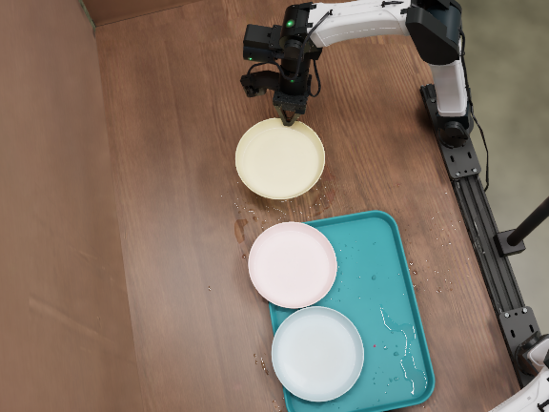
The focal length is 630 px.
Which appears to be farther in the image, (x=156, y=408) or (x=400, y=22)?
(x=156, y=408)

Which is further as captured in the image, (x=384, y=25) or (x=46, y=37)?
(x=46, y=37)

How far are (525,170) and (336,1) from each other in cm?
102.5

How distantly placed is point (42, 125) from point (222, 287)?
0.505 meters

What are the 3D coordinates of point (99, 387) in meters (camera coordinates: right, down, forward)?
(-0.272, 0.283, 0.993)

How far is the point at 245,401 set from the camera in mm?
1236

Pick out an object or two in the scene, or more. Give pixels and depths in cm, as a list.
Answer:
- light blue plate (315, 367): 123.5 cm
- pale yellow plate (284, 153): 130.4 cm
- pale pink plate (287, 273): 129.8 cm

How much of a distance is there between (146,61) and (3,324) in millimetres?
932

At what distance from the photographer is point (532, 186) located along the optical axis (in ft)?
7.004

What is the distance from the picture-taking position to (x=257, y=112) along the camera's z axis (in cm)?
145.0

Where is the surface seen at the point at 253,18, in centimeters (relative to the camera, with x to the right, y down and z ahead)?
(-5.2, -45.8, 153.7)

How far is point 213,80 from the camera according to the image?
1483mm

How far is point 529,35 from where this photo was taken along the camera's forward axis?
2.339 meters

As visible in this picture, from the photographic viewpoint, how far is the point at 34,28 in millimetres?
1056

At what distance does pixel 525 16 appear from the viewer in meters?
2.368

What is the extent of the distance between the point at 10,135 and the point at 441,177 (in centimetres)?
89.5

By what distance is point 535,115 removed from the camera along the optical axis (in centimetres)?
222.5
